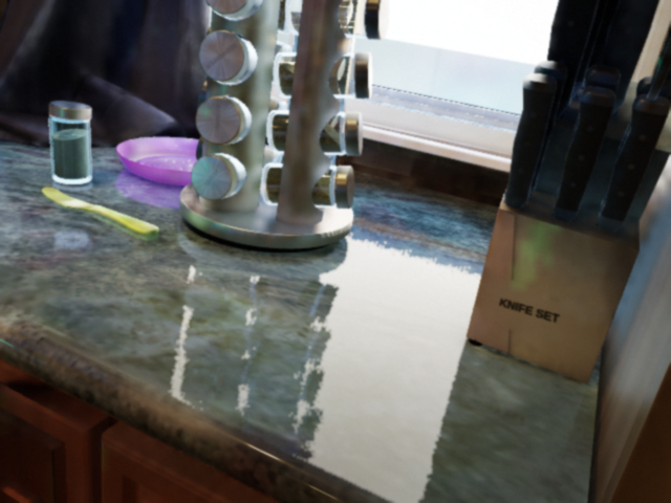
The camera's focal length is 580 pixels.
The camera sees the point at (314, 246) at a depth of 59.6 centimeters.
The camera sees the spice jar at pixel (347, 131) at a depth of 56.2 centimeters.
The camera sees the wooden knife block at pixel (562, 274) at a depth of 42.1 centimeters.
The camera sees the pepper container at pixel (68, 166) at a depth of 67.6 centimeters.
The camera sees the point at (647, 227) at a depth of 49.0 centimeters.
